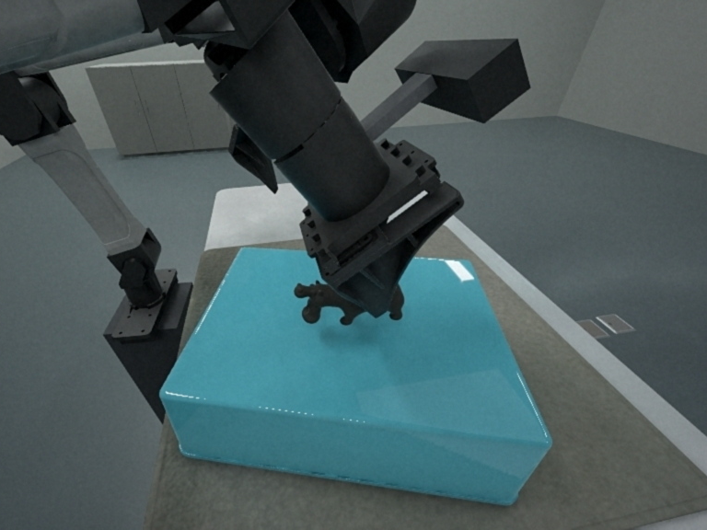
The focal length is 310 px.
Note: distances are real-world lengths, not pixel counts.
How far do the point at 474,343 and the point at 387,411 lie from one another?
111mm

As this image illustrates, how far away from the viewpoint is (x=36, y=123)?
0.332 meters

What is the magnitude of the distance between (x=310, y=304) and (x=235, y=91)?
0.557 ft

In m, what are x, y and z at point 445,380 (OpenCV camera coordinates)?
(0.072, 0.095, 0.266)

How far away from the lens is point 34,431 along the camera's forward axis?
88.6 centimetres

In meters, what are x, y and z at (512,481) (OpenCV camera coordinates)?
(0.122, 0.172, 0.265)

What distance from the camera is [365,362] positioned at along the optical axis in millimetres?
272

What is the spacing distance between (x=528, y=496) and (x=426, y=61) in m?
0.360

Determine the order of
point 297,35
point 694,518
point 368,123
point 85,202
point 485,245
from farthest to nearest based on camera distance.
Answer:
1. point 485,245
2. point 85,202
3. point 694,518
4. point 368,123
5. point 297,35

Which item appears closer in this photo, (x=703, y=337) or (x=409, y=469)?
(x=409, y=469)

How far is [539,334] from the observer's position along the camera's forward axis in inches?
17.82

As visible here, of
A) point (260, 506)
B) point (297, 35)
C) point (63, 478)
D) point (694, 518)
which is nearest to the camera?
point (297, 35)

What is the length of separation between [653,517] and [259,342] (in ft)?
1.194

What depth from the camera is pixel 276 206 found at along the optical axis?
0.723 m

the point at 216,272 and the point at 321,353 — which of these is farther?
the point at 216,272

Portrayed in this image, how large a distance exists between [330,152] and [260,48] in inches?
2.29

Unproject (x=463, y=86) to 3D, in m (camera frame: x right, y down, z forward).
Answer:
(0.051, -0.088, 0.159)

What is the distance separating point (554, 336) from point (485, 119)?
385 mm

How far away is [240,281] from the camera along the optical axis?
34.5 cm

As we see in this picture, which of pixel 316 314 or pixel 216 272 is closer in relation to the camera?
pixel 316 314

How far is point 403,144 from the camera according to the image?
22.7 centimetres

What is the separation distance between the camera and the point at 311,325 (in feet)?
0.986

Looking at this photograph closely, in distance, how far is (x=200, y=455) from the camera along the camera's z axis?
27.6cm
